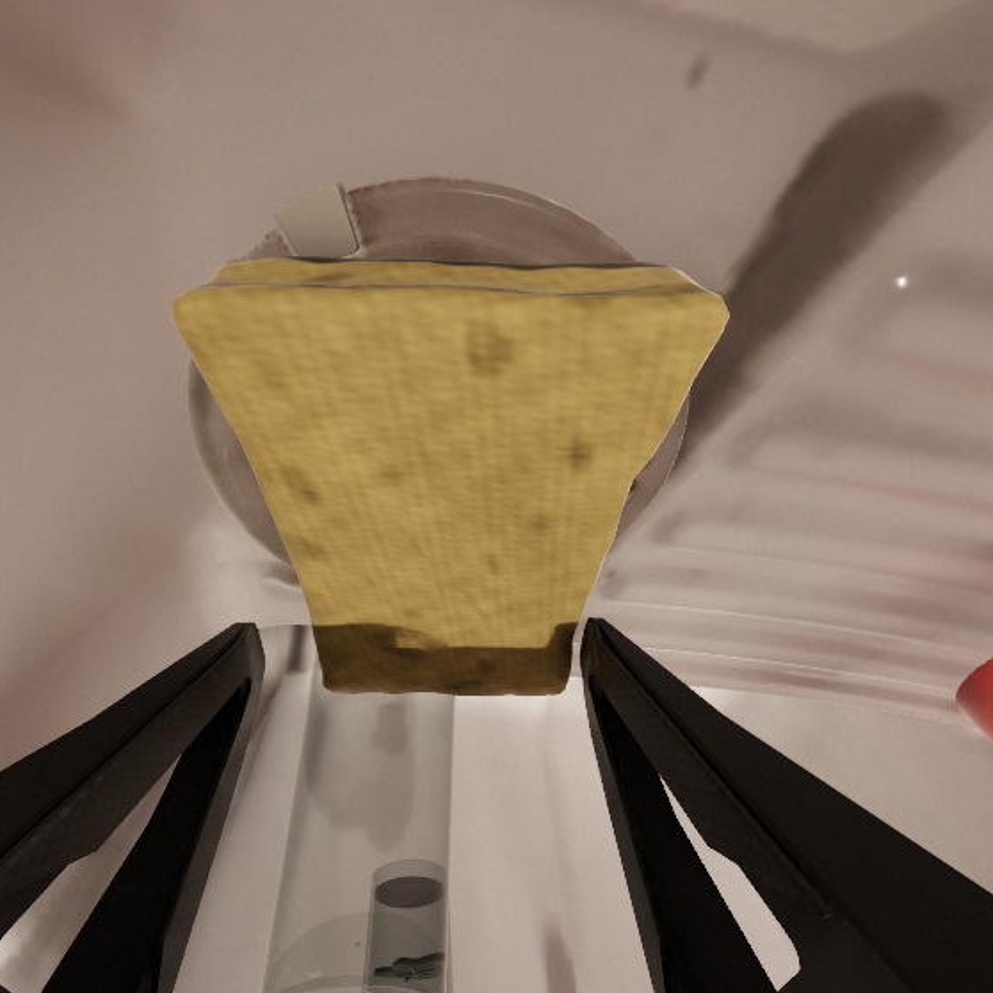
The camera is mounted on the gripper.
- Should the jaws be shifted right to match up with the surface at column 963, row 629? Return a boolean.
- true
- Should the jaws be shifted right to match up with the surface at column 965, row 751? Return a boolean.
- true
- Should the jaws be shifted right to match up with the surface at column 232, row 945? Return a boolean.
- false
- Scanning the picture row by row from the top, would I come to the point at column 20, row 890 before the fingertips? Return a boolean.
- false
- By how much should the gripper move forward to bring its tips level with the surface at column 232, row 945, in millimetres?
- 17mm
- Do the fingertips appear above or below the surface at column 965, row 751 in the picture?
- above
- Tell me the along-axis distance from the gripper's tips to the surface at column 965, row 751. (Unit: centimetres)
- 8.4cm
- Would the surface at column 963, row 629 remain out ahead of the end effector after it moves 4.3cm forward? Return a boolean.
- false
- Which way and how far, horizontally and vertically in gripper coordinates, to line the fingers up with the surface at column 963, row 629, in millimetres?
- 157mm to the right, 15mm down
